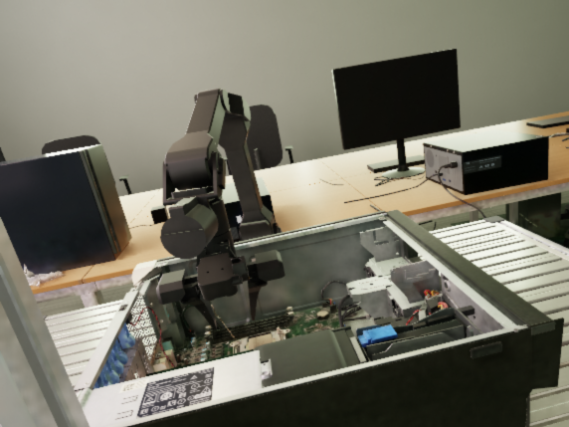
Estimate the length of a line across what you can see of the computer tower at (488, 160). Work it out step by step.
True span ≈ 45.2 cm
Opposite edges: (425, 172), (548, 150)
Apparent span = √((548 − 425)² + (172 − 150)²) = 125 px
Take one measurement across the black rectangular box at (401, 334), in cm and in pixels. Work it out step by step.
True span ≈ 11.0 cm
Opposite edges: (359, 341), (467, 325)
Apparent span = √((467 − 359)² + (341 − 325)²) = 109 px
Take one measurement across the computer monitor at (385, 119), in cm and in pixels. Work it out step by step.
True span ≈ 54.3 cm
Opposite edges: (339, 126), (459, 109)
Apparent span = √((459 − 339)² + (126 − 109)²) = 121 px
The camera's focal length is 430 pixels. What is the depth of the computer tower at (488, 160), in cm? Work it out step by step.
Depth = focal length × true span / apparent span = 430 × 45.2 / 125 = 155.5 cm
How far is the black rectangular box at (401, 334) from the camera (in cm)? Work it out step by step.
Depth = focal length × true span / apparent span = 430 × 11.0 / 109 = 43.4 cm
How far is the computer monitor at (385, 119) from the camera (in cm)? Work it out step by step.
Depth = focal length × true span / apparent span = 430 × 54.3 / 121 = 193.0 cm
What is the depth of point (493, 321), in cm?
46.8
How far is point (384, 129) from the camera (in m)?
1.870
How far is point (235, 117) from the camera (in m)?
0.794
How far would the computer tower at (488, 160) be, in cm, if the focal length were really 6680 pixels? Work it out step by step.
Depth = focal length × true span / apparent span = 6680 × 45.2 / 125 = 2415.5 cm
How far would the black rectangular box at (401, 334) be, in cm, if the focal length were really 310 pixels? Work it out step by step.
Depth = focal length × true span / apparent span = 310 × 11.0 / 109 = 31.3 cm
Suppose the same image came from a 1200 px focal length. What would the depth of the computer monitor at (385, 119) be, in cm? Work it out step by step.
Depth = focal length × true span / apparent span = 1200 × 54.3 / 121 = 538.5 cm
